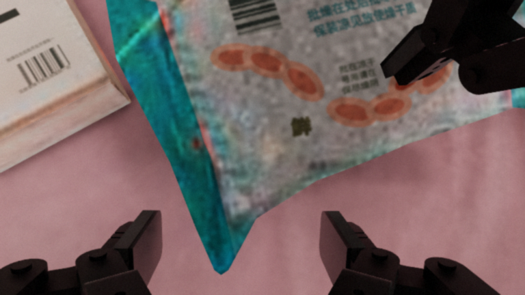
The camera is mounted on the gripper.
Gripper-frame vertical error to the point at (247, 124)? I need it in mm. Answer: It's 45 mm up in the gripper's frame.
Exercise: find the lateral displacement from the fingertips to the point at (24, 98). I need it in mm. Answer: Roughly 134 mm left for the point at (24, 98).
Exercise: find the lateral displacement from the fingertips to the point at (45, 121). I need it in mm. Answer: Roughly 123 mm left for the point at (45, 121).
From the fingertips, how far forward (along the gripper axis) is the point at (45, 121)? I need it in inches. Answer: Still 3.1 in.
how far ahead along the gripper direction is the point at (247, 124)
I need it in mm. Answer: Approx. 14 mm.
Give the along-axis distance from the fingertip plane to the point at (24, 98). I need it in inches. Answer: 3.1 in or so.
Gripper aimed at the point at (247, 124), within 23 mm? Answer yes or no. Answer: No.
